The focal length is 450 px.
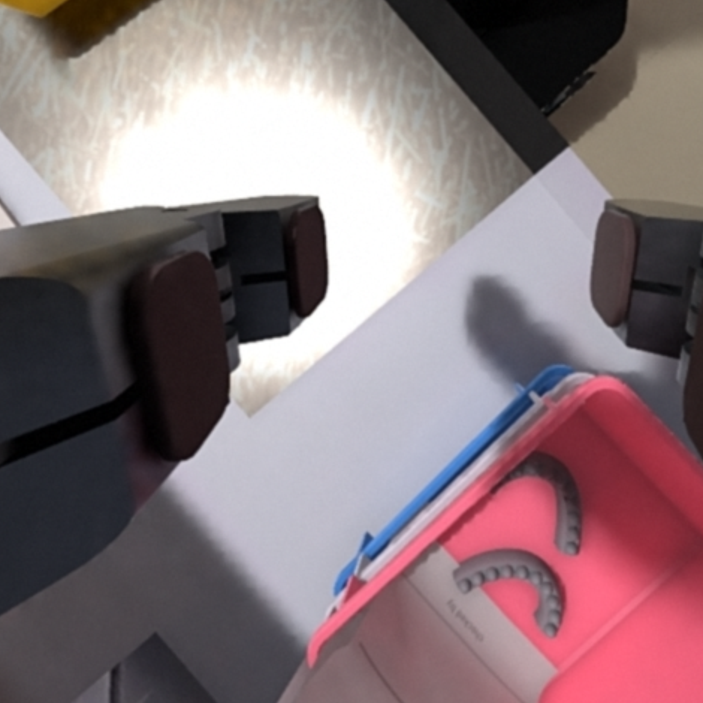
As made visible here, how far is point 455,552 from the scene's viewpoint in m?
0.272

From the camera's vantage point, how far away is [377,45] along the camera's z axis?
0.288m

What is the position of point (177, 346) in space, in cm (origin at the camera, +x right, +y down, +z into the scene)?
(-2.3, -0.2, 6.9)

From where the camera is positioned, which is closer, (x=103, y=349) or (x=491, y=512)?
(x=103, y=349)

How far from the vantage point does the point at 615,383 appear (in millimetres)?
175

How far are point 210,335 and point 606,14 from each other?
968 mm

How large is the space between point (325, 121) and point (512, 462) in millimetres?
253

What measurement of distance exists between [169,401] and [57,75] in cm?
38.6

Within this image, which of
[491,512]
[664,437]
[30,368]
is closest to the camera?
[30,368]

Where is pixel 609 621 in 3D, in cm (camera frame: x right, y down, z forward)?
(15.2, 15.5, 25.8)

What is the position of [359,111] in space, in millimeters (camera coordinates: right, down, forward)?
(7, -169, 298)

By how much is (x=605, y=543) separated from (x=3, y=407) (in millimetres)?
289

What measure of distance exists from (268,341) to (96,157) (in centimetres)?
17.8

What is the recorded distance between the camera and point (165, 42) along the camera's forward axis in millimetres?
321

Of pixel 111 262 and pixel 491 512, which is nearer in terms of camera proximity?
pixel 111 262

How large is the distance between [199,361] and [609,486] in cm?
25.4

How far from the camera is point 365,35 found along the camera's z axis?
11.38 inches

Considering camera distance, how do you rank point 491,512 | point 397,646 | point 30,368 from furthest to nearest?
point 491,512 > point 397,646 > point 30,368

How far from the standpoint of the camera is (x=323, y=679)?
200 mm

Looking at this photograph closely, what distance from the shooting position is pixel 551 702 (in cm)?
26.2

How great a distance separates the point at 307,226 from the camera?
12.3cm

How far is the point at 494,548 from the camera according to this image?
0.874 ft

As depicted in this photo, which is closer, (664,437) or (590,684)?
(664,437)
